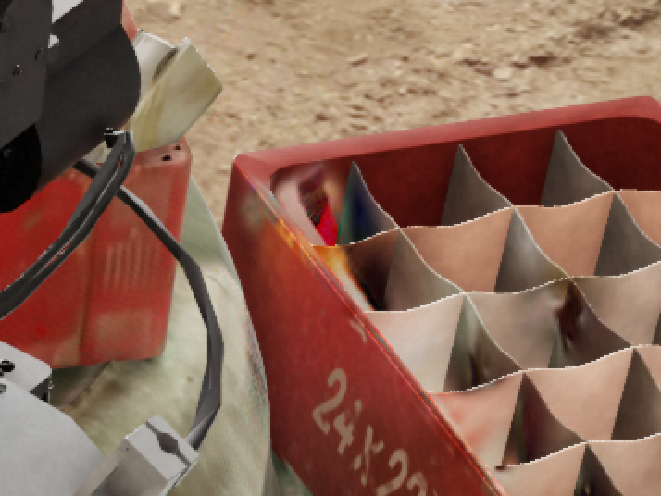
The point at <358, 482> — depth?
A) 3.3 ft
B) 13.1 ft
C) 6.6 ft
D) 25.9 ft
C
What's the distance to the point at <561, 210> from the camera position?
A) 3.2 ft
B) 6.9 ft
C) 0.7 ft
D) 1.5 ft
B
Looking at this photo, is the point at <641, 145> or the point at <208, 426> farther from where the picture was taken?
A) the point at <208, 426>
B) the point at <641, 145>
B
the point at <237, 391> or the point at <56, 104> nearer to camera
A) the point at <237, 391>
B) the point at <56, 104>
B
What's the distance to the point at <476, 169> from the camera position?
A) 7.0 ft
B) 10.1 ft
A
